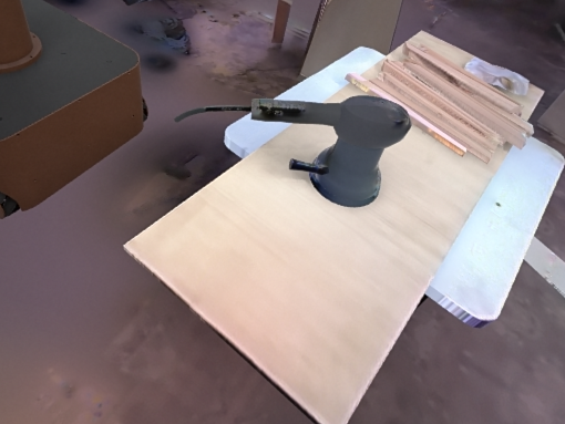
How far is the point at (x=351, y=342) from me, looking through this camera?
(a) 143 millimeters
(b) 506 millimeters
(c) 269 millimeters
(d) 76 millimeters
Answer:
(b)
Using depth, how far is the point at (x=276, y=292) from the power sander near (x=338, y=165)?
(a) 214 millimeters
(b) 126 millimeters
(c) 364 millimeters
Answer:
(a)
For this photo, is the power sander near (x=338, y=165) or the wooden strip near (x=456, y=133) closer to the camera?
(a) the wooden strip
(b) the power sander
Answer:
(b)
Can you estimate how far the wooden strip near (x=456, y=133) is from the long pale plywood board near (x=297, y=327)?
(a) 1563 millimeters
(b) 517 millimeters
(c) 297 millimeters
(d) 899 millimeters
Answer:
(b)
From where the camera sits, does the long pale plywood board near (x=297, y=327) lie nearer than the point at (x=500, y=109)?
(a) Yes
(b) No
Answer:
(a)
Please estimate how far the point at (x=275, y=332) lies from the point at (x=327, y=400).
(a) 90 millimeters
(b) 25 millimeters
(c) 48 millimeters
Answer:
(a)
